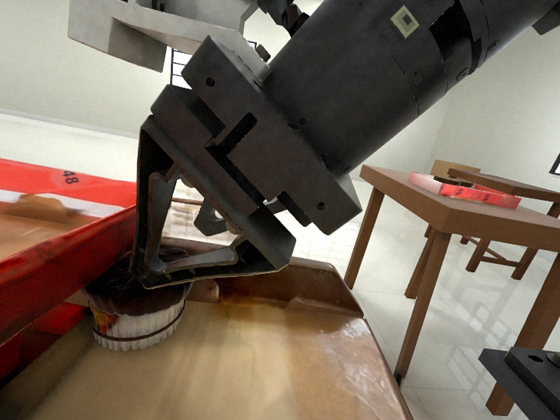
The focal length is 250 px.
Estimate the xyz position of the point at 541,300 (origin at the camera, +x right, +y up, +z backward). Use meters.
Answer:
(0.851, -0.293, -0.830)

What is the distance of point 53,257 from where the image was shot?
0.337 feet

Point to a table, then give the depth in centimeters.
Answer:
(551, 303), 81.0 centimeters

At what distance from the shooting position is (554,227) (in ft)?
2.334

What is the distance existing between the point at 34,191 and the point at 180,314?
14.6 centimetres

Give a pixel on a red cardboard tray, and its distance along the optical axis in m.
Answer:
[435, 185], 0.871 m

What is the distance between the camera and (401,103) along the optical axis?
84 mm

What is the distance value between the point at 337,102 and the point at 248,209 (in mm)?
45

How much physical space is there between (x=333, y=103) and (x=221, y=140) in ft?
0.127

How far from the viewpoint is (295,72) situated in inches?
3.35

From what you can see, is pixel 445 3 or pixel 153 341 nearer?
pixel 445 3

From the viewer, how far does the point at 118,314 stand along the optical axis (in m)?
0.141

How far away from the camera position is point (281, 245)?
0.085 m

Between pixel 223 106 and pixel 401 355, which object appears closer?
pixel 223 106

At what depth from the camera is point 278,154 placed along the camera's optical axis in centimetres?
6.9

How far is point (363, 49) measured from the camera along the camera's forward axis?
3.01 inches

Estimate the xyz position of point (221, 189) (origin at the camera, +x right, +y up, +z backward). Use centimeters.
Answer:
(-1.8, 0.6, -7.7)

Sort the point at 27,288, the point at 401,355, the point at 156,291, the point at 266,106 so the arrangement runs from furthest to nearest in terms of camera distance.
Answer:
the point at 401,355 → the point at 156,291 → the point at 27,288 → the point at 266,106

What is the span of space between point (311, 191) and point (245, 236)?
0.083ft
